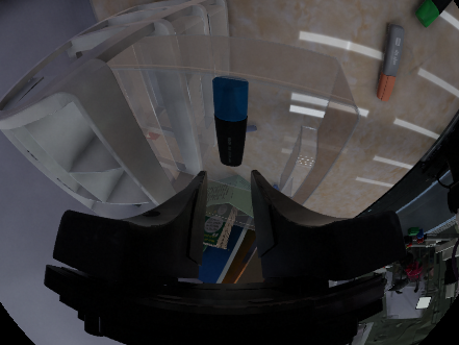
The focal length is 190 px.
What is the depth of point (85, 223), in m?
0.032
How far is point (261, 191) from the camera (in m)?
0.102
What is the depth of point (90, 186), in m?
0.140
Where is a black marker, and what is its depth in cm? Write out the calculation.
Location: (226, 136)
Endpoints: (217, 140), (244, 140)
Size in the image = 244 - 217 = 27 px
Actual size ≈ 2.5 cm
Depth = focal length · actual size / size in the image = 190 · 2.5 / 27 = 17.6 cm
